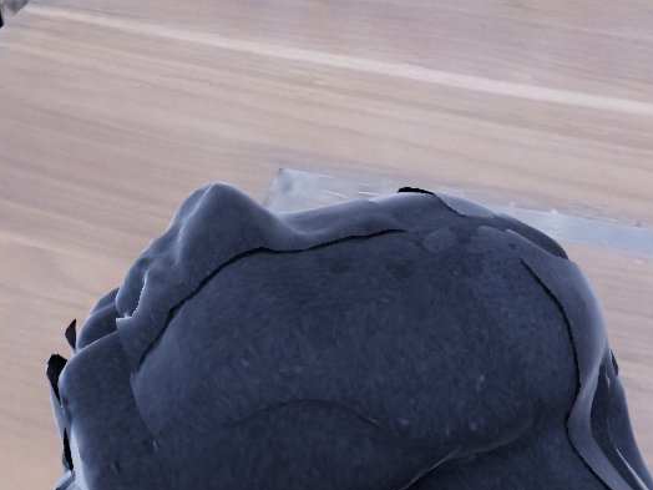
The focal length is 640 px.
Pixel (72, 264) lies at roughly 12 inches from the camera.
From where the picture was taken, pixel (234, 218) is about 6 inches away.
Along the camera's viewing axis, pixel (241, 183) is 13 inches out.
